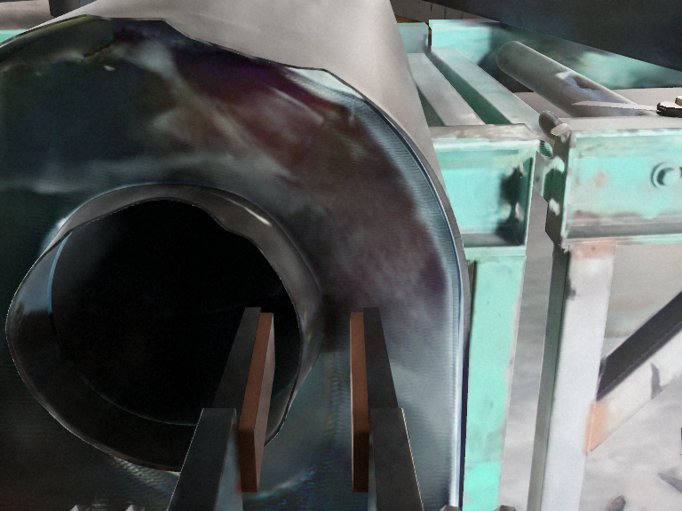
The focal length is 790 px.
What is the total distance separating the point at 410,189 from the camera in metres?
0.189

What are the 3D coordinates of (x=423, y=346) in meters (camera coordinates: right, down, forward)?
(0.021, 0.024, 0.206)

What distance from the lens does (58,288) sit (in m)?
0.206

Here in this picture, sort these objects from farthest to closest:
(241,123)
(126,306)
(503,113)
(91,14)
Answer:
(503,113) → (126,306) → (241,123) → (91,14)

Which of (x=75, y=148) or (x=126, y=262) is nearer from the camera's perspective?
(x=75, y=148)

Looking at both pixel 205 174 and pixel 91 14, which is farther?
pixel 205 174

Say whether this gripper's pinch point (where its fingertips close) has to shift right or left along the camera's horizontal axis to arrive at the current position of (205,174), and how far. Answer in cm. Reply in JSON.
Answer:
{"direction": "left", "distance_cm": 2.5}

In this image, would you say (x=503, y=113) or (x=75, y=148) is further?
(x=503, y=113)

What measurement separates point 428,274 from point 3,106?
0.354 feet

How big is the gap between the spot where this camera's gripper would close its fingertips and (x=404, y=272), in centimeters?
2.8

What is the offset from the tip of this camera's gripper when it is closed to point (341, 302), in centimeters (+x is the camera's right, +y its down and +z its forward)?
(0.7, -0.8, 0.9)

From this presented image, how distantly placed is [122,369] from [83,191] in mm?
61

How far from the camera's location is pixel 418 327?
204 millimetres

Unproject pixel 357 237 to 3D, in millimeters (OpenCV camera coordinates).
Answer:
(4, -4, 194)

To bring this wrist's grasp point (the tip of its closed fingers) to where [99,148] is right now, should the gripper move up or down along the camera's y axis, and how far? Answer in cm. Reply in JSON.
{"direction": "up", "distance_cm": 4.5}

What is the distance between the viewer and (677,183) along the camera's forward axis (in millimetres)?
682

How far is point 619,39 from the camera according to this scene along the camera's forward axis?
893mm

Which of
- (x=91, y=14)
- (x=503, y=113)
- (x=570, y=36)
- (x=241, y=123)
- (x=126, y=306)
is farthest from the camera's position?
(x=570, y=36)

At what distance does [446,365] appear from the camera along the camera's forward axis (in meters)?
0.209

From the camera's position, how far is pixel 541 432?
754 mm

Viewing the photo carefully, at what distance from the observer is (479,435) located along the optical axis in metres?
0.702

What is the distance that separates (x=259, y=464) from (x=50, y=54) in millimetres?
101

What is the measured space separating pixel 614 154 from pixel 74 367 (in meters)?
0.556

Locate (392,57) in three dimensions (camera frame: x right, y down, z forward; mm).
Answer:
(17, -65, 258)

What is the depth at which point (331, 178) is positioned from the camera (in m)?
0.189

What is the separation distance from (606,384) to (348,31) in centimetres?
57.8

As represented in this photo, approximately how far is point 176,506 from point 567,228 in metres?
0.600
